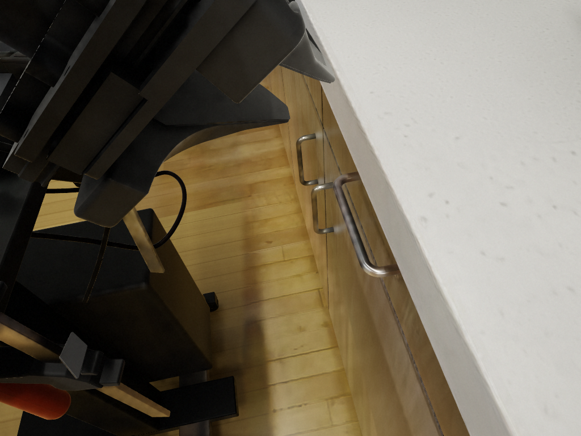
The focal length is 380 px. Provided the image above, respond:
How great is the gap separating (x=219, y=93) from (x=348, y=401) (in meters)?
0.898

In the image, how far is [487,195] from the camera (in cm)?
16.5

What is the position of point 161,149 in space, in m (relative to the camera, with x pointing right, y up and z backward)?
(-0.038, 0.020, -0.112)

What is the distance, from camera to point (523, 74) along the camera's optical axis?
217mm

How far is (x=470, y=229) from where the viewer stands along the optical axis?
6.08 inches

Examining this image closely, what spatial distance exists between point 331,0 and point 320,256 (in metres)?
0.636

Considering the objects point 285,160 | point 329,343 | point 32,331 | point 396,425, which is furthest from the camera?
point 285,160

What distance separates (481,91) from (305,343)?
877 mm

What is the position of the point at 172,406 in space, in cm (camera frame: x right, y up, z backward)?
(-25.9, -41.3, -83.9)

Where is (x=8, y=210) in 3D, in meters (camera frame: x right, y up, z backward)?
(-0.181, 0.005, -0.247)

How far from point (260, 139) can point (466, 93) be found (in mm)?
1349

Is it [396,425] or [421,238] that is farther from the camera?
[396,425]

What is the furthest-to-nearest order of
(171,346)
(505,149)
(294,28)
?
(171,346), (505,149), (294,28)

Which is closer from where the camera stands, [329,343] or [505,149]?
[505,149]

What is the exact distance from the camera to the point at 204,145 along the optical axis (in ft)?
5.019

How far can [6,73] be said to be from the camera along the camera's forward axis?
286 millimetres

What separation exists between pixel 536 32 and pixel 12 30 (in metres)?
0.279

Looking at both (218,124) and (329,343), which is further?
(329,343)

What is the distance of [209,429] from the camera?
81.0 cm

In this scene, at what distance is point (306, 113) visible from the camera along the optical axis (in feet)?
2.092

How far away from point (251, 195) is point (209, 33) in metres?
1.275

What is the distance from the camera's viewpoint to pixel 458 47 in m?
0.240

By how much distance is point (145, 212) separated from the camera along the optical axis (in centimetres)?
64.8
